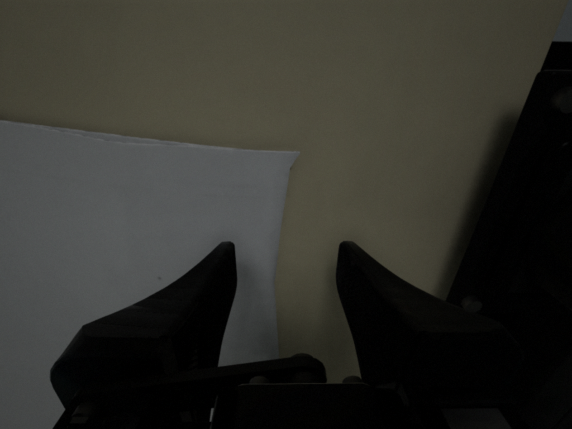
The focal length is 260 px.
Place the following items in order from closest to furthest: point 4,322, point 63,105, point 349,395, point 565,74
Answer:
point 349,395 → point 565,74 → point 63,105 → point 4,322

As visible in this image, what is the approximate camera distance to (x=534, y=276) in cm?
12.3

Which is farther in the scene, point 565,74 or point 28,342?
point 28,342

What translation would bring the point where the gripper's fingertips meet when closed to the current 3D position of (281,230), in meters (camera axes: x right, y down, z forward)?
(-0.003, -0.012, 0.022)

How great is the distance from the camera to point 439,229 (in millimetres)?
149

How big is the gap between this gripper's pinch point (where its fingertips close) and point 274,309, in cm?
6.5

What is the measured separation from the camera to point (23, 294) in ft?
0.531

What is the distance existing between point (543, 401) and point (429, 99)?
0.287m

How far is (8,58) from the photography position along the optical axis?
108 mm

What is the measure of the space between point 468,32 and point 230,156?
11.3 cm

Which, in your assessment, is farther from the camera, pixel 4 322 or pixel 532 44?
pixel 4 322

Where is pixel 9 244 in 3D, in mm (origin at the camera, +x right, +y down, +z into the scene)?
(-154, 17, 145)

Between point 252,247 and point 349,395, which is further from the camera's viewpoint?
point 252,247

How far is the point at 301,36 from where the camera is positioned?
4.18 inches

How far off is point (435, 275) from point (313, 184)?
101mm

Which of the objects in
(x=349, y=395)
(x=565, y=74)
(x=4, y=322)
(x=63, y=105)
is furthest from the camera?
(x=4, y=322)

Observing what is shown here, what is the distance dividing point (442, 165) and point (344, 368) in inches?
6.58

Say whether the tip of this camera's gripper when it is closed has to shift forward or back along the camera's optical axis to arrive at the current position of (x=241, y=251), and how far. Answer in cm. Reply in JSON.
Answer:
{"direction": "forward", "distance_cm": 2.5}

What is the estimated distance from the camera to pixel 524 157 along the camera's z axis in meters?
0.110

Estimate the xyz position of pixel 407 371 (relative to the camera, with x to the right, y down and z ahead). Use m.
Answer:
(0.028, 0.036, 0.060)

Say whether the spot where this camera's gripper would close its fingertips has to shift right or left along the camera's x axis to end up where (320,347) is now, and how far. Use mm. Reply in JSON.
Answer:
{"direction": "right", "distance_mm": 25}

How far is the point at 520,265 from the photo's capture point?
12.4 cm

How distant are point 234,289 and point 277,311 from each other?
6.4 centimetres

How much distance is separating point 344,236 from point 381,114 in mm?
67

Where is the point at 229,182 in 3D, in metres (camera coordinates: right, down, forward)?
(-0.028, -0.016, 0.131)

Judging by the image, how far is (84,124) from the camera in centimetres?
12.0

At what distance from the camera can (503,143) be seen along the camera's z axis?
128 mm
